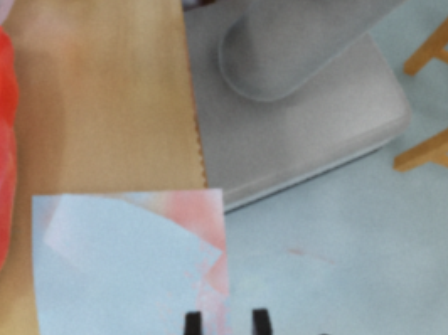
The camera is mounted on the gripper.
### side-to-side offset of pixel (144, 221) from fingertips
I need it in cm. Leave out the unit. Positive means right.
-4.8

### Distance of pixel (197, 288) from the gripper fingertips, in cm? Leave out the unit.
4.4

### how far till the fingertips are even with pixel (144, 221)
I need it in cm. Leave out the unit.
5.8

